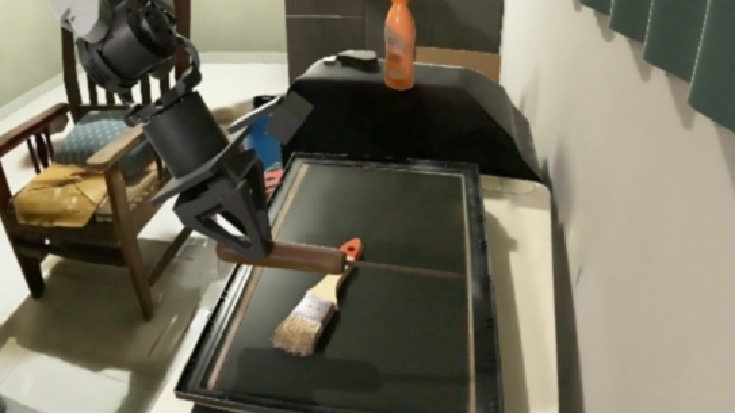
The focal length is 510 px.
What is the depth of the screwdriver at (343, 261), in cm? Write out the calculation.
True size: about 22.4 cm
Edges: (215, 247), (464, 275)
Size in the image = sqrt((464 - 215)^2 + (275 - 247)^2) = 251 px
Depth = focal length * true size / size in the image = 510 * 22.4 / 251 = 45.5 cm
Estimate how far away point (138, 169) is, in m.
1.55
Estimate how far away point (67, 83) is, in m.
1.68
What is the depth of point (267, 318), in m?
0.49
